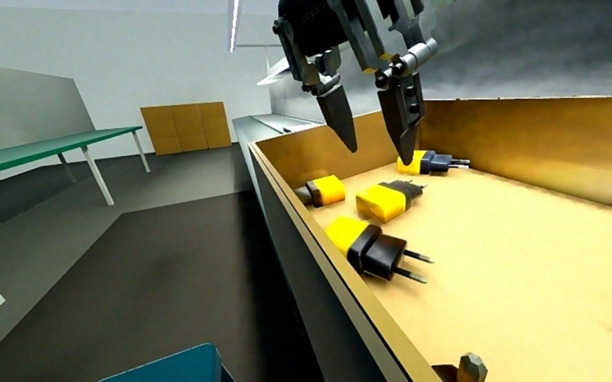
What distance is pixel 288,169 from the camera at (cm)? Leave out the unit.
27.2

Where along the depth axis is the charger located at 398,199, counting from the camera (cm)? Leave out the unit.
19.6

What's the camera depth reading for pixel 183,337 (cm)? Leave out the unit.
102.5

Can you tell if pixel 158,269 is more than 90 centimeters away from the camera?
Yes

Could you estimate how far pixel 166,322 is from the camera (cm)? Leave out the unit.
110.4

Find the depth of pixel 158,326. [cm] Leave out the unit.
108.7

Please tell me the depth of pixel 536,363 as seen from the camera. [cm] Leave out the unit.
9.4

